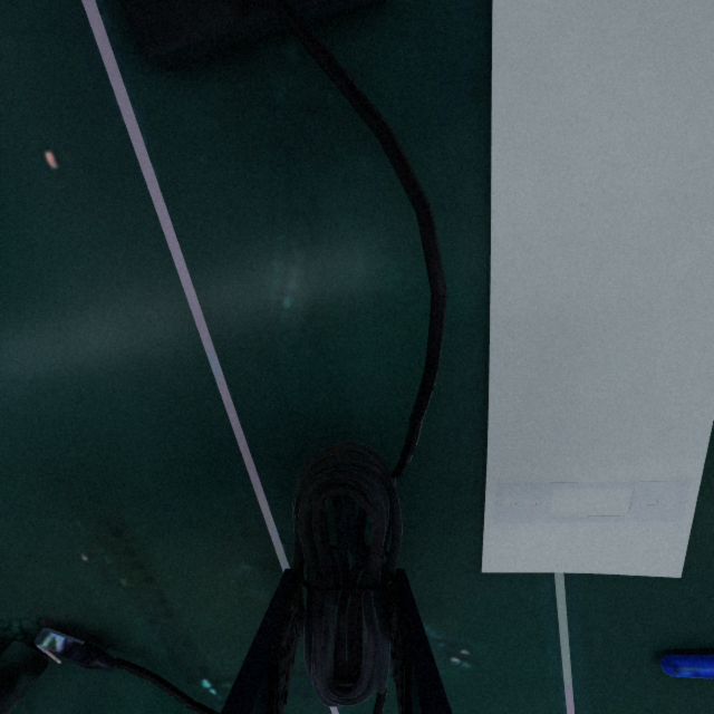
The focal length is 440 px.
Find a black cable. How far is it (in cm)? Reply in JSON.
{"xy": [319, 51], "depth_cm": 10.2}
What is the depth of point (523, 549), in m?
0.204
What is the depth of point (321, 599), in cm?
16.4
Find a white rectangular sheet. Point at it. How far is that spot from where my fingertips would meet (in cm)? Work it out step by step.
Where the fingertips would meet: at (344, 603), depth ≈ 17.2 cm
White rectangular sheet: at (659, 514), depth ≈ 19.7 cm
Forward = object depth − fingertip depth = 19.7 − 17.2 = 2.5 cm
Right of the fingertips ≈ 14.1 cm
Down from the fingertips ≈ -2.6 cm
Total distance = √(forward² + right² + down²) = √(2.5² + 14.1² + (-2.6)²) = 14.6 cm
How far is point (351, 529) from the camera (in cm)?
16.2
